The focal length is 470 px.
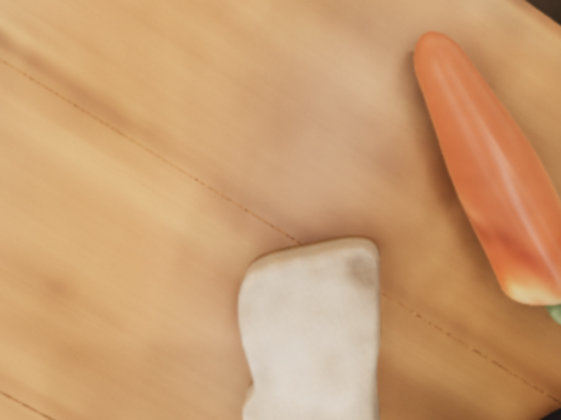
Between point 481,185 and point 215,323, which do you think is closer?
point 481,185

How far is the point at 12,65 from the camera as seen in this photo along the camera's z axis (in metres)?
0.231

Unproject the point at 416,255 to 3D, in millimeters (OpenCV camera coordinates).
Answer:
(68, 23, 232)

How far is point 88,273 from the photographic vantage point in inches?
9.56

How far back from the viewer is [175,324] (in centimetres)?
24.4

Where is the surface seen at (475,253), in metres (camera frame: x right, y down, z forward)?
(0.098, 0.022, 0.230)

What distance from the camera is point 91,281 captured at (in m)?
0.243

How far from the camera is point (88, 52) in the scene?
0.228 meters

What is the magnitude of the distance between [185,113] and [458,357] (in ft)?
0.605

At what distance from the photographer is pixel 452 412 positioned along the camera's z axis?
24.3 cm

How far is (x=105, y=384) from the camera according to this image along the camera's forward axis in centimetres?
25.1

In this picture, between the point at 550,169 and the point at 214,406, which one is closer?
the point at 550,169

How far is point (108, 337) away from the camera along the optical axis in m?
0.247

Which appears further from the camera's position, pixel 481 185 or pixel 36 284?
pixel 36 284

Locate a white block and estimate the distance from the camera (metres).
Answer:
(320, 417), 0.221 metres

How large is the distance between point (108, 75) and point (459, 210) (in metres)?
0.180

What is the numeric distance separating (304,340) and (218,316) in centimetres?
5.1

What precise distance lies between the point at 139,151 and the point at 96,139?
0.068 ft
